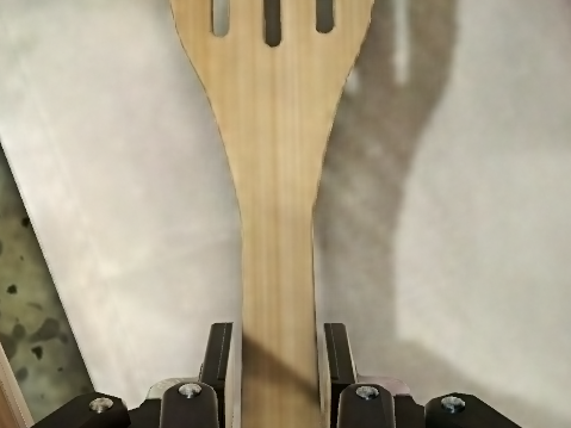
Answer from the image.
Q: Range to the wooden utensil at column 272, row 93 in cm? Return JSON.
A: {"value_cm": 20.1}
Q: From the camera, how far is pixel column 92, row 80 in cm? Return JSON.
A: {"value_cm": 23.5}
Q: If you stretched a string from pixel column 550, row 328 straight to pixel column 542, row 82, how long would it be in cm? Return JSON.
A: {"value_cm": 7.9}
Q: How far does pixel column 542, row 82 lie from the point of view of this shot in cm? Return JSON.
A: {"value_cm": 23.2}
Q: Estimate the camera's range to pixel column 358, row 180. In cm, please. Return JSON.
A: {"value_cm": 23.4}
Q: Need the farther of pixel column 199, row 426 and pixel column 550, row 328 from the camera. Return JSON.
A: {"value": "pixel column 550, row 328"}
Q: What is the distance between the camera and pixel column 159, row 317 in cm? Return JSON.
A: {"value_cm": 23.7}
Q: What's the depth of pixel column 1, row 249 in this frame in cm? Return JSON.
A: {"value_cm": 24.6}
